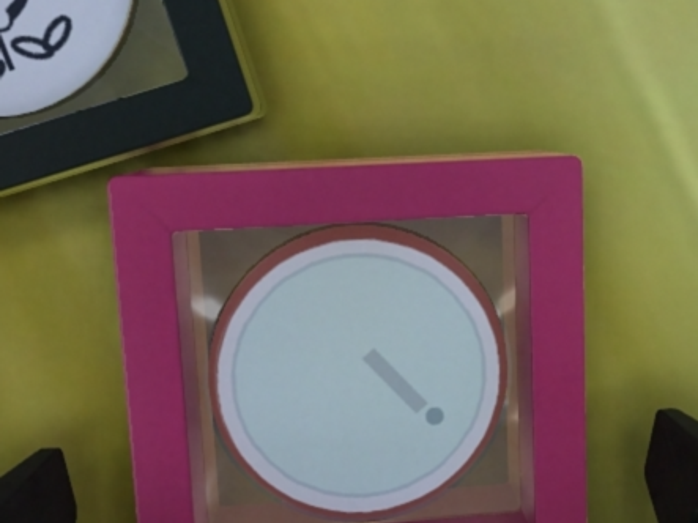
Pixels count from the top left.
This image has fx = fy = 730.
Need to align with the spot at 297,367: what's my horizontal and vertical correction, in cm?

The sideways and vertical offset from the gripper's axis to the spot at 297,367 is 1.0 centimeters left and 1.2 centimeters up.

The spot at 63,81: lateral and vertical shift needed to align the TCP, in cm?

Aligning the claw with the spot at 63,81 in the end effector's frame takes 4.2 centimeters left and 5.4 centimeters up.

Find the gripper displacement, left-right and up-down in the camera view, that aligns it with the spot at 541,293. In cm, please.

Before approaching the spot at 541,293, the arm must first move 2.7 centimeters right and 2.6 centimeters up.

